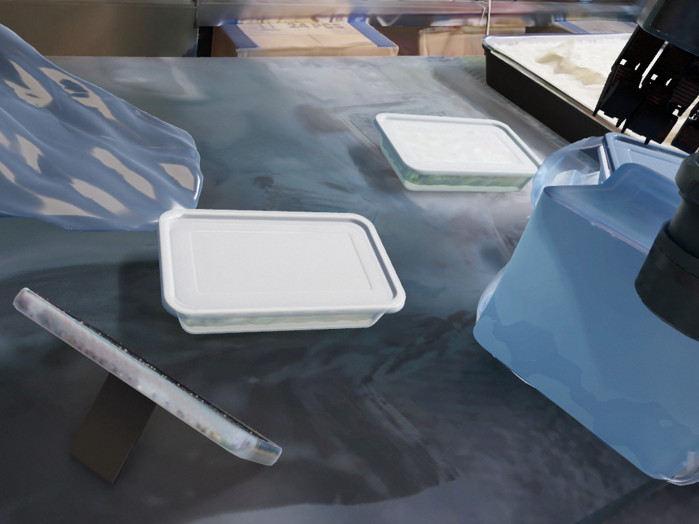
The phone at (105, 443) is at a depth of 31.4 cm.
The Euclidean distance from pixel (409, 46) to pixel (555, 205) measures 78.6 cm.
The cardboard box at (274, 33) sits 79.1 cm from the camera.
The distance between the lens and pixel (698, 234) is 23.6 cm.
